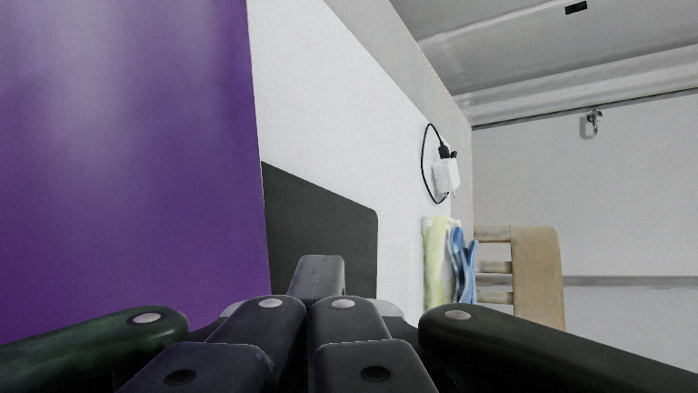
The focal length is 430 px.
Compare the spot at pixel [10, 189] with the blue cloth located at [458, 251]: which one is closer to the camera? Tell me briefly. Answer: Going with the spot at pixel [10, 189].
Need depth of the spot at pixel [156, 88] from the camera. Round it. Tell me briefly. Answer: Somewhere near 8 inches.
please estimate depth for the spot at pixel [117, 306]
Round it. Answer in a sentence. Answer: It's about 7 inches away.
Which has the larger depth value, the spot at pixel [51, 268] or the spot at pixel [278, 85]? Tell me briefly. Answer: The spot at pixel [278, 85].
Please tell me the depth of the spot at pixel [269, 112] as seen from the camera. Round it. Answer in a sentence. Answer: The spot at pixel [269, 112] sits about 13 inches away.
Find the distance between the spot at pixel [322, 216] and the camera. Round it. Tell me briefly. Answer: Maybe 14 inches.
Distance, the blue cloth located at [458, 251] to the spot at pixel [117, 306]? Round it. Tell me briefly. Answer: ~19 inches
